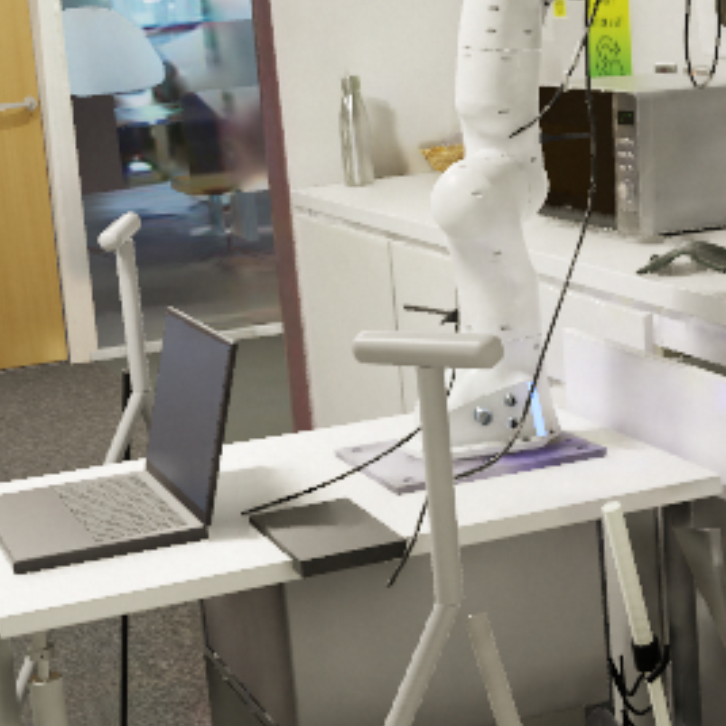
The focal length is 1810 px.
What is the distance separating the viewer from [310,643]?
7.136ft

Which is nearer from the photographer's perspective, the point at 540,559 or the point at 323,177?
the point at 540,559

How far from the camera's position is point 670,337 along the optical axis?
268.2 cm

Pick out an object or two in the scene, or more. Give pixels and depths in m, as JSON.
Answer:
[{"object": "laptop", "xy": [96, 510], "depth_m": 2.299}]

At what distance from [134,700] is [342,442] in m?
1.251

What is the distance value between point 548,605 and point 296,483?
37.9 centimetres

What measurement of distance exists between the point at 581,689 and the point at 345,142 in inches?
81.97

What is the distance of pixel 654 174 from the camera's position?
297.2 cm

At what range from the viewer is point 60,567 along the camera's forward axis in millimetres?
2141

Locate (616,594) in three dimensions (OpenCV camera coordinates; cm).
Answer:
(41.4, 37.9, 294.5)

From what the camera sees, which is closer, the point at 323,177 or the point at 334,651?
the point at 334,651

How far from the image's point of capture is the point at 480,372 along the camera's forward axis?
2414 mm

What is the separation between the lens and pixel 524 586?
7.413ft

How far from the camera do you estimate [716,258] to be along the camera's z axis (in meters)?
2.706

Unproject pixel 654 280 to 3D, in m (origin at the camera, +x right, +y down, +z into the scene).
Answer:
(0.431, -0.123, 2.665)

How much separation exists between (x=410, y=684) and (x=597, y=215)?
1490mm

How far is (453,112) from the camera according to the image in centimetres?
434.8
